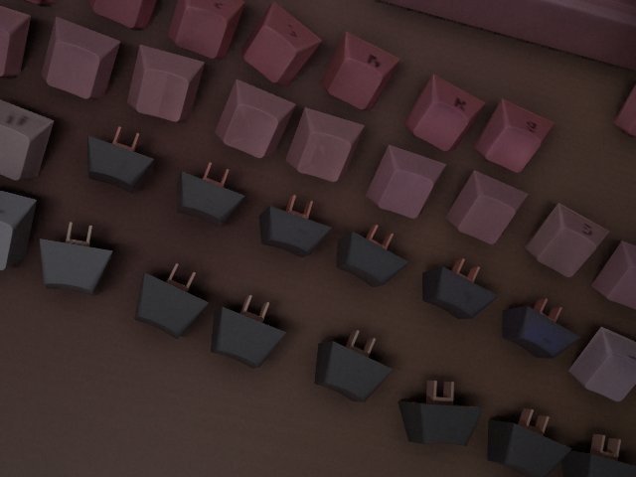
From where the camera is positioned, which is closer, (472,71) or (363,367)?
(363,367)

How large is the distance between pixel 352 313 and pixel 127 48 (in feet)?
0.334

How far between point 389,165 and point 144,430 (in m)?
0.101

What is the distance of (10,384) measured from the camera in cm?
24.0

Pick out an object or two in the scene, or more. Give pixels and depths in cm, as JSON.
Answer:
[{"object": "pink keycap", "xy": [282, 58], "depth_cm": 27.2}, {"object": "keyboard keycap", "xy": [86, 64], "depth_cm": 25.4}]

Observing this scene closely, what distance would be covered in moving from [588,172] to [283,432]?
0.435 feet

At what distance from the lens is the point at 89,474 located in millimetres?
240

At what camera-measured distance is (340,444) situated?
25.9 centimetres

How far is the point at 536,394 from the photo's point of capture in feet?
0.914

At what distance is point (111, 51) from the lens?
0.840 feet

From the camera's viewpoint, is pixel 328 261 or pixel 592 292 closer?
pixel 328 261

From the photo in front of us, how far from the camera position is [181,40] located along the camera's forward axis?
0.271 meters

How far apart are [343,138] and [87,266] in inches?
3.16

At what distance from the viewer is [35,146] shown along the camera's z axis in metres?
0.246

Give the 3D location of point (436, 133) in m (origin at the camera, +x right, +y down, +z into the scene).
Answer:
(0.036, -0.032, 0.284)

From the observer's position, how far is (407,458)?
263mm

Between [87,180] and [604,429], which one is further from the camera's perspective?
[604,429]

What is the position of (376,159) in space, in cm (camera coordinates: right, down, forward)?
(1.8, -2.4, 28.5)
